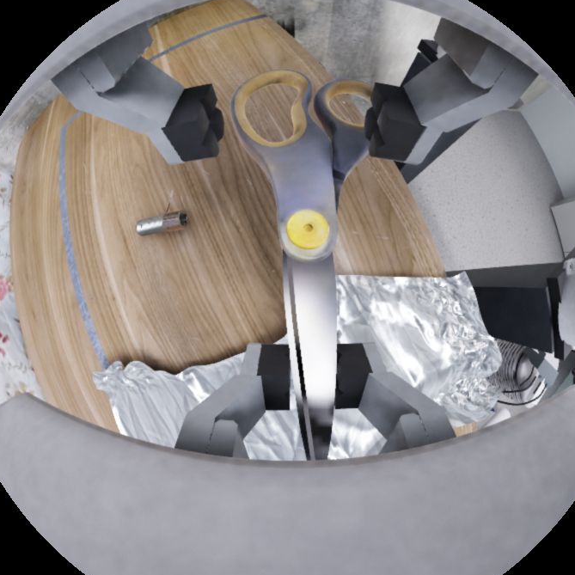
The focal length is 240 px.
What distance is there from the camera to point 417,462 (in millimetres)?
30

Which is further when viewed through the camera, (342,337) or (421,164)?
(421,164)

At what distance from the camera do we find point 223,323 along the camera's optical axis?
25.8 centimetres

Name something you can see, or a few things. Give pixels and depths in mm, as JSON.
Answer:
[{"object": "scissors", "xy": [327, 159], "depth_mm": 82}, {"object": "threaded metal cylinder", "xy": [168, 222], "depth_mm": 237}]

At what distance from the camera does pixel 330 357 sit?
0.245 feet

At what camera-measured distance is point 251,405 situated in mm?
63

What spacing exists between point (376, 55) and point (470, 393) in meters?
1.176

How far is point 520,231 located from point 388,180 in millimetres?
1730

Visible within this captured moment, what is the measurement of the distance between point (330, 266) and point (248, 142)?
61mm

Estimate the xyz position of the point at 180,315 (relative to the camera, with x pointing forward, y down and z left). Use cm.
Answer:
(26.0, 3.1, 12.7)

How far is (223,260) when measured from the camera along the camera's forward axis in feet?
0.845

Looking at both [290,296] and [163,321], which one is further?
[163,321]

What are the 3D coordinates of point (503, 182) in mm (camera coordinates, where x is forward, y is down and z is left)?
(1068, -766, -1499)

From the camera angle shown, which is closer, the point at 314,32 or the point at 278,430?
the point at 278,430

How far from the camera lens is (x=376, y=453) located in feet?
0.769

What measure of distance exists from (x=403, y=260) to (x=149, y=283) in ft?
1.001

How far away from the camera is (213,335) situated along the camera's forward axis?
0.258 metres

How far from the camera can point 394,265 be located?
251 millimetres
